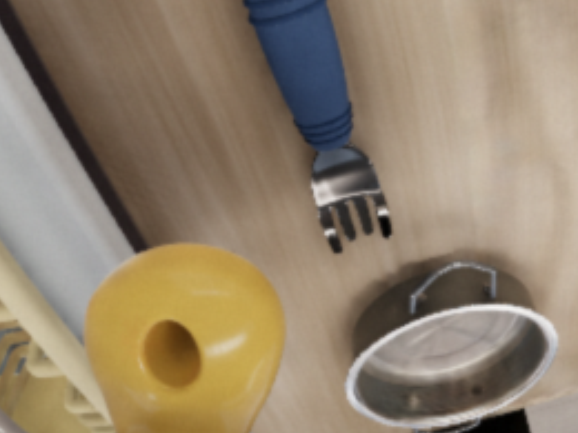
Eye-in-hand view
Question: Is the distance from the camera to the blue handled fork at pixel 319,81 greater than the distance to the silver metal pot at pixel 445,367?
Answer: Nope.

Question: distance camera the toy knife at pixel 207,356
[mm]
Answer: About 71 mm.

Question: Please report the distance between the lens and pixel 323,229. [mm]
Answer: About 249 mm.

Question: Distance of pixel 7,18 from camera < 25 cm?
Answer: Yep.

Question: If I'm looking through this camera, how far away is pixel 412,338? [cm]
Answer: About 31.0 cm.

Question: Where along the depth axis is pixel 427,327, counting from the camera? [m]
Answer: About 0.305 m.

